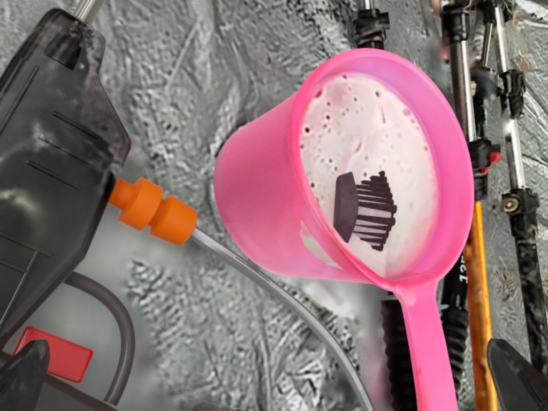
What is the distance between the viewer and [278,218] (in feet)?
1.141

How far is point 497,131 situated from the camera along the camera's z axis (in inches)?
24.48

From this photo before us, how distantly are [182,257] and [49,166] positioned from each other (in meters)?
0.113

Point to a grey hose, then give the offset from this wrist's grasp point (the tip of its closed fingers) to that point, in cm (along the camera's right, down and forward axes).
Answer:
[307,317], offset (2.5, 5.2, 26.9)

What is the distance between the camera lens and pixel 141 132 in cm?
38.2

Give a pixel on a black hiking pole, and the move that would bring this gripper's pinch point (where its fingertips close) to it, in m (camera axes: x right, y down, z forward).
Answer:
(518, 203), offset (0.232, -0.028, 0.412)

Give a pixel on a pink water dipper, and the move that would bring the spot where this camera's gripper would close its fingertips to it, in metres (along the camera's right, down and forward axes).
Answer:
[269,160], offset (-0.001, -0.052, 0.193)

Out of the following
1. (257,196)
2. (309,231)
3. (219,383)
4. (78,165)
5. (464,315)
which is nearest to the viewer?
(78,165)

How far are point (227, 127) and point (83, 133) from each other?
128 mm

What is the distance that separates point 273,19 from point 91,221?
0.238 metres

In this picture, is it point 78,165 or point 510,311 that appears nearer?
point 78,165

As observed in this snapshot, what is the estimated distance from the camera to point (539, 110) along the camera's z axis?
0.678 m

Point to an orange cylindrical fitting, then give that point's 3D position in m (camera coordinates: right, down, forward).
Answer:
(138,204), at (-0.076, 0.000, 0.330)

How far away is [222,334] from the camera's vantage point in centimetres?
39.4

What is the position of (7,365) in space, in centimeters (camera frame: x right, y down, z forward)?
(-5.5, 3.3, 12.3)

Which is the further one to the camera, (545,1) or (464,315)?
(545,1)

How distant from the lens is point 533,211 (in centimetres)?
56.3

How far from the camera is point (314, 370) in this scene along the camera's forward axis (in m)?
0.434

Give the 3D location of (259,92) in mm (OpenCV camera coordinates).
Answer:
(-11, -85, 444)

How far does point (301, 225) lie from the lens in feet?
1.102

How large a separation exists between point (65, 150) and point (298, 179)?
0.401 ft

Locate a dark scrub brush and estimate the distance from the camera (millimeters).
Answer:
(355, 202), 337 millimeters
